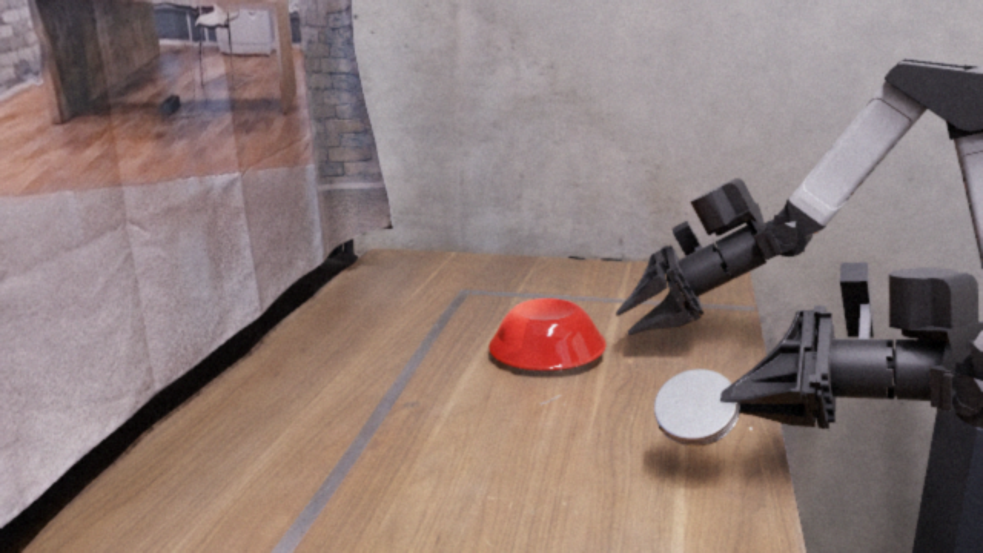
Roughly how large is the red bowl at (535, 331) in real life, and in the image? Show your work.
True size ≈ 14.6 cm
Edge pixels: (494, 334), (600, 334)
Apparent size = 600 - 494 = 106 px
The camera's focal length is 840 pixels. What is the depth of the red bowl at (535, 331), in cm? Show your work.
Distance = focal length × true size / apparent size = 840 × 14.6 / 106 = 115.7 cm
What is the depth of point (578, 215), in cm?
159.1
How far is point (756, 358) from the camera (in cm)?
115.9
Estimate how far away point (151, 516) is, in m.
0.823
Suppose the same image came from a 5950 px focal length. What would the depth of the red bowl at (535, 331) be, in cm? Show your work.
Distance = focal length × true size / apparent size = 5950 × 14.6 / 106 = 819.5 cm
